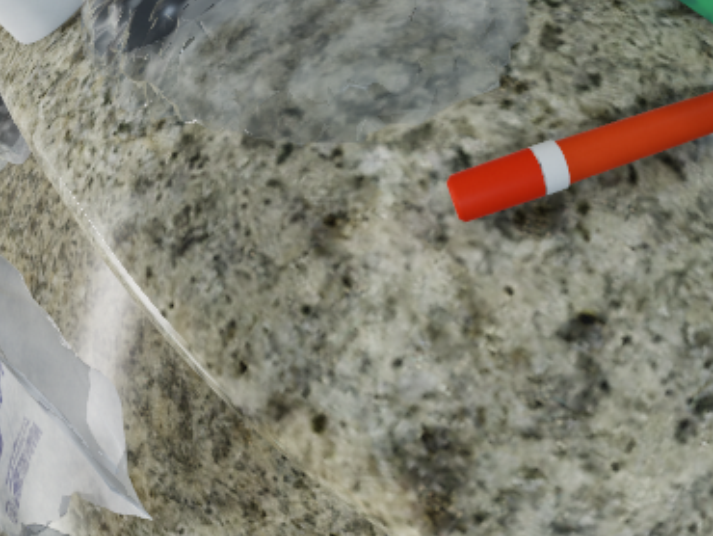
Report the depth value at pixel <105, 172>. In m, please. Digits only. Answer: 0.207
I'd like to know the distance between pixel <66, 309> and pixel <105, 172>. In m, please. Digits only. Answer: 0.208
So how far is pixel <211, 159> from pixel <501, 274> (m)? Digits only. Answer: 0.130
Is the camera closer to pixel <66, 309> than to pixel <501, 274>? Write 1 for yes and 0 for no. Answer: 0
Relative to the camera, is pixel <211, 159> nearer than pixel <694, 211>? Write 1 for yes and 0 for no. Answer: 0
